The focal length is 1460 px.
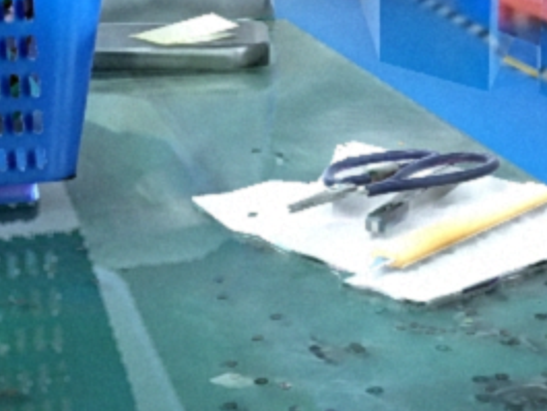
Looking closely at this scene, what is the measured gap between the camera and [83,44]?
58.4 cm

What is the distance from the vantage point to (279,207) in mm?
591

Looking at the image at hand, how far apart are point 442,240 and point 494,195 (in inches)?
3.06

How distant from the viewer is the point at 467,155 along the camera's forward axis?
24.83 inches

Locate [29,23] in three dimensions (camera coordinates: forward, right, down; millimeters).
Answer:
(570, -92, -69)

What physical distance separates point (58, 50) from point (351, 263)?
14.7cm

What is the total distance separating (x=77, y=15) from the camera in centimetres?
57.6

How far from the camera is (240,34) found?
2.928 ft

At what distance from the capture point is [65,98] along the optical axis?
589 mm

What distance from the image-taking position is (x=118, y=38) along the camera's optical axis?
0.89 metres

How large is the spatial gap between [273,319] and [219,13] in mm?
554

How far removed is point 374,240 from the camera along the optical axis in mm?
548

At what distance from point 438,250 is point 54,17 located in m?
0.17

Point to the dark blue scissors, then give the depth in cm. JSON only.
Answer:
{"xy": [395, 178], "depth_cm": 58.7}

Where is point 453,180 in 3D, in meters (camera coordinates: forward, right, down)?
(0.583, 0.072, -0.010)
